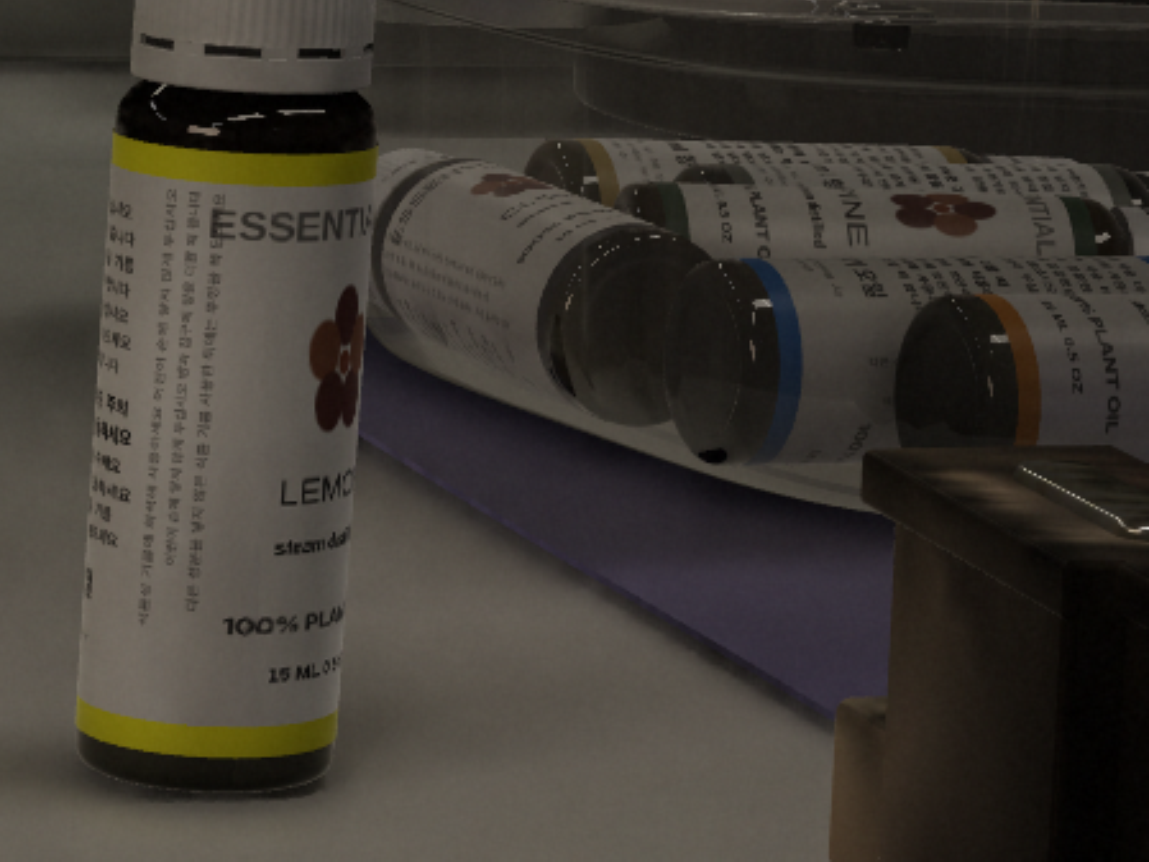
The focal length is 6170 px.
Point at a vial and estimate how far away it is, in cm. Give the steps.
Location: (188, 492)
Edge pixels: (100, 345), (363, 364)
Apparent size = sqrt((363 - 100)^2 + (364 - 345)^2) = 264 px
True size ≈ 2.4 cm
Depth = focal length * true size / apparent size = 6170 * 2.4 / 264 = 56.1 cm
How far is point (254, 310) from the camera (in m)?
0.55
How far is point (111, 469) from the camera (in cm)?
55.6
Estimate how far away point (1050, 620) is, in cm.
32.8
